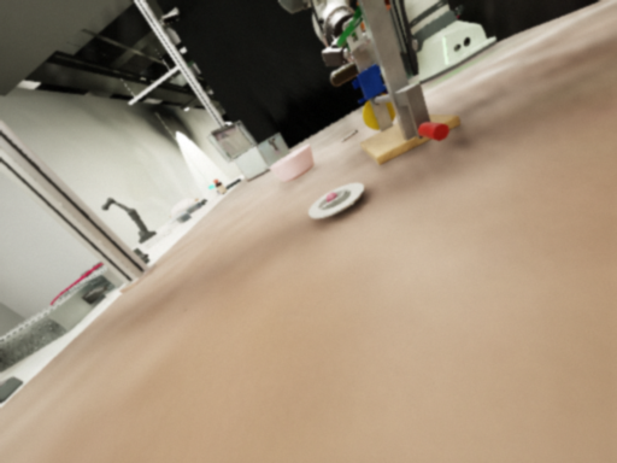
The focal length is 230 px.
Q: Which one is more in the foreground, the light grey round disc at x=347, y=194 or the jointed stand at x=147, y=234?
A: the light grey round disc
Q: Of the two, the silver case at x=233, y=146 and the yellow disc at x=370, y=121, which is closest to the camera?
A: the yellow disc
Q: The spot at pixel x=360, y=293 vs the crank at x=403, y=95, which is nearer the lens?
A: the spot at pixel x=360, y=293
